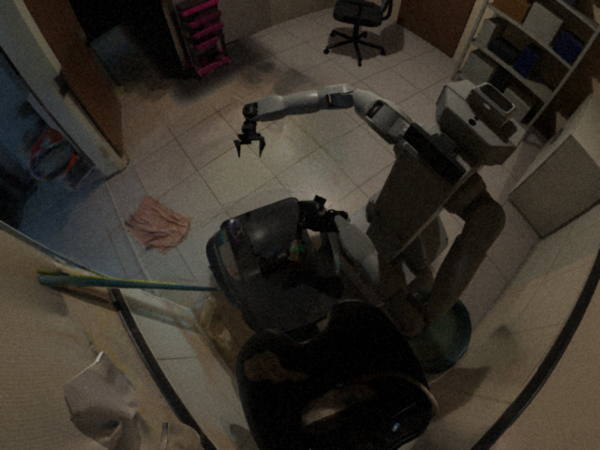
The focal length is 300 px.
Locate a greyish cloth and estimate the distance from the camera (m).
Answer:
(114, 397), 0.375 m

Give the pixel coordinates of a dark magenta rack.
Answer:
(195,22)

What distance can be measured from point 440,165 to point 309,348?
0.655m

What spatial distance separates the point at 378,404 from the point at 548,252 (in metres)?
1.589

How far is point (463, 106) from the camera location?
0.702 meters

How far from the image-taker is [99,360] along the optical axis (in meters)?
0.490

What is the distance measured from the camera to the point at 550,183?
5.017 ft

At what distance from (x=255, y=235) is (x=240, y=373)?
75.5 cm

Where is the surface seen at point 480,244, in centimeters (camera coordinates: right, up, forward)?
(52.6, -5.6, 75.9)

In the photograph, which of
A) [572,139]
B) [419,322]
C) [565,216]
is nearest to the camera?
[419,322]

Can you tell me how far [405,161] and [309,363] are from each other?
0.703 meters

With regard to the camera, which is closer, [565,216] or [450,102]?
[450,102]

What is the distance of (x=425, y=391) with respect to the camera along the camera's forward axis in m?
0.762

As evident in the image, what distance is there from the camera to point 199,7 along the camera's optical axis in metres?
1.850

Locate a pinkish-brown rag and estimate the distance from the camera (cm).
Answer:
(164, 236), 186.2 cm

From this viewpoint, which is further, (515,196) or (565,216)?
(515,196)

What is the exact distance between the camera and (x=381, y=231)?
1.276 meters

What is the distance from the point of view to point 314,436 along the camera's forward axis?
85.1cm

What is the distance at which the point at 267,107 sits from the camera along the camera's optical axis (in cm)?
124.5

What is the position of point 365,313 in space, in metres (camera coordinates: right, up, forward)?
(0.199, -0.271, 0.870)
